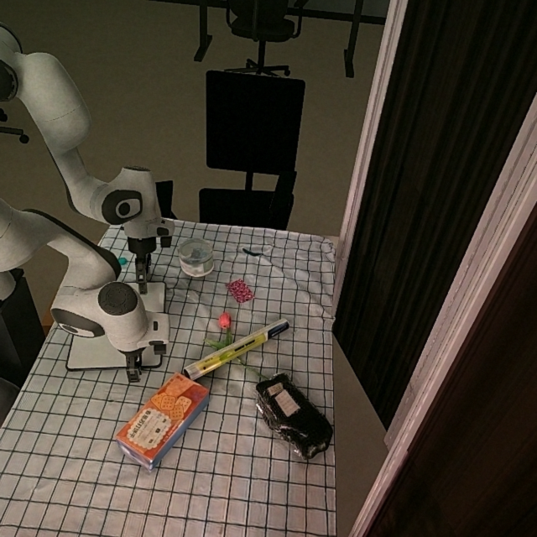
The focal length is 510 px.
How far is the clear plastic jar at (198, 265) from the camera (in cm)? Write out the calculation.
Physical span: about 9.5 cm
Endpoints: (181, 268), (213, 264)
Span in pixels = sqrt((213 - 181)^2 + (268 - 264)^2) = 32 px
Depth = focal length * physical span / span in pixels = 510 * 9.5 / 32 = 151.4 cm
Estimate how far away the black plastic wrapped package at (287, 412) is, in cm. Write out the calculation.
Physical span: about 21.3 cm
Endpoints: (259, 382), (322, 451)
Span in pixels = sqrt((322 - 259)^2 + (451 - 382)^2) = 93 px
Depth = focal length * physical span / span in pixels = 510 * 21.3 / 93 = 116.8 cm
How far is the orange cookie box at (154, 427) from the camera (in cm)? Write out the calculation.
Physical span: about 20.5 cm
Endpoints: (129, 457), (194, 381)
Span in pixels = sqrt((194 - 129)^2 + (457 - 381)^2) = 100 px
Depth = focal length * physical span / span in pixels = 510 * 20.5 / 100 = 104.5 cm
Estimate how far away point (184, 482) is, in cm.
103.3
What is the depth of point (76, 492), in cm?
100.1
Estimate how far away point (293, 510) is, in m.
1.01
